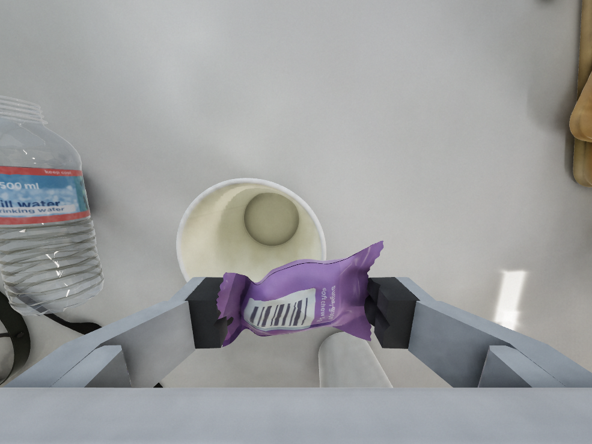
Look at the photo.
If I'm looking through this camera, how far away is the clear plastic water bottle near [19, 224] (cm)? Somewhere near 15.6 cm.
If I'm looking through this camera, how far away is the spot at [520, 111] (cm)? Somewhere near 19.8 cm.
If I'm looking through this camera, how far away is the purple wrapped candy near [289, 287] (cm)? Somewhere near 6.0 cm.
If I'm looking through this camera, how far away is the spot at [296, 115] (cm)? Somewhere near 19.6 cm.
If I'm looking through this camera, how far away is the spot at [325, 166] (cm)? Somewhere near 20.7 cm.
